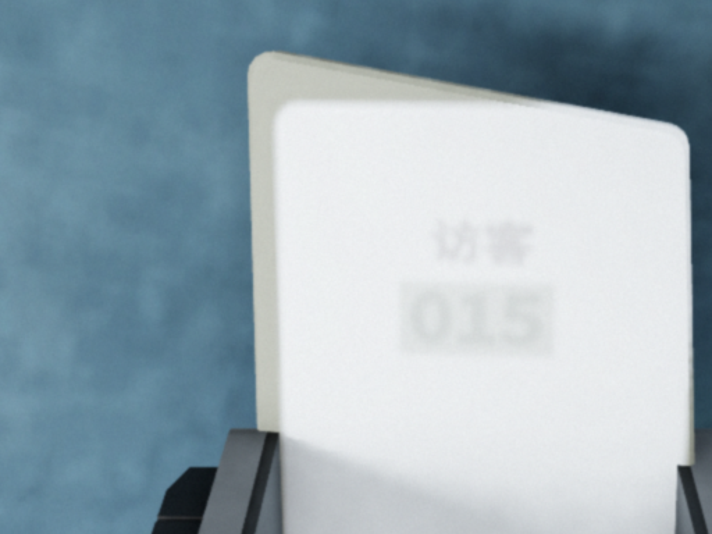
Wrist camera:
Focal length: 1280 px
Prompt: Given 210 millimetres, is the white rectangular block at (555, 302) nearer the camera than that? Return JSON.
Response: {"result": true}

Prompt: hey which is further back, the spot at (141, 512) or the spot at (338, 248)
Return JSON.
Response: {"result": "spot at (141, 512)"}

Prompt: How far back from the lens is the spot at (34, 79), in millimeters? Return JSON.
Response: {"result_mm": 201}

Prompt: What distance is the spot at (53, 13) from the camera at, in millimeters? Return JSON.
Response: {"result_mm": 196}

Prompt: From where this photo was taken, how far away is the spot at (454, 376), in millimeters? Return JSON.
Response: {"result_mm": 160}

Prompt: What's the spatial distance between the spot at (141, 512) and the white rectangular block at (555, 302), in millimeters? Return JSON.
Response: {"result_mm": 114}

